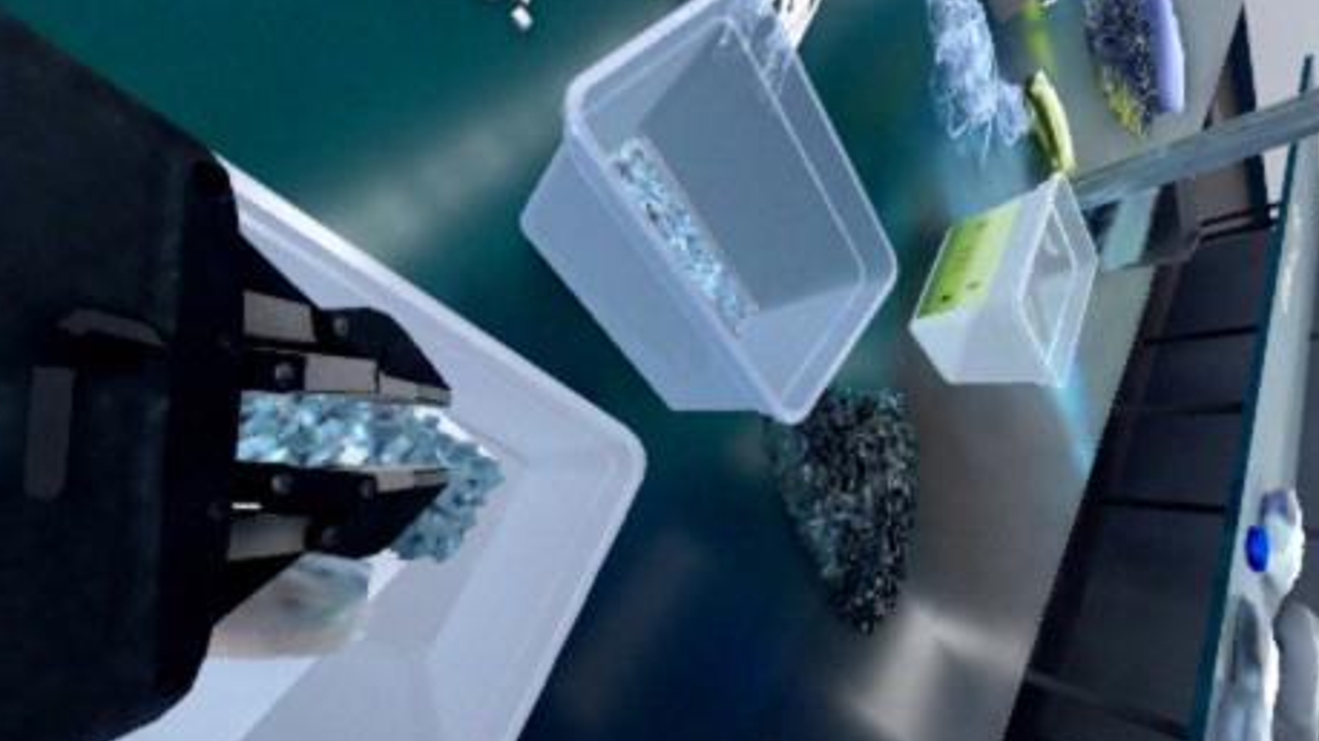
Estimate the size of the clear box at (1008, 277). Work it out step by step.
Real size ≈ 21.2 cm
Opposite edges: (981, 381), (1030, 193)
Apparent size = √((1030 - 981)² + (381 - 193)²) = 194 px
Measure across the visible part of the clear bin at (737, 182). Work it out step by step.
Real size ≈ 20.3 cm
Opposite edges: (606, 54), (827, 385)
Apparent size = √((827 - 606)² + (385 - 54)²) = 398 px
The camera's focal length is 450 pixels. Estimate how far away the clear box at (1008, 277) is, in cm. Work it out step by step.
Depth = focal length · real size / apparent size = 450 · 21.2 / 194 = 49.2 cm
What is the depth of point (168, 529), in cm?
6.0
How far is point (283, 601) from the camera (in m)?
0.165
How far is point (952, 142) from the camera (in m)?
0.596
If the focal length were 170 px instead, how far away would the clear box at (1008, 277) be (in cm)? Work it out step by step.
Depth = focal length · real size / apparent size = 170 · 21.2 / 194 = 18.6 cm
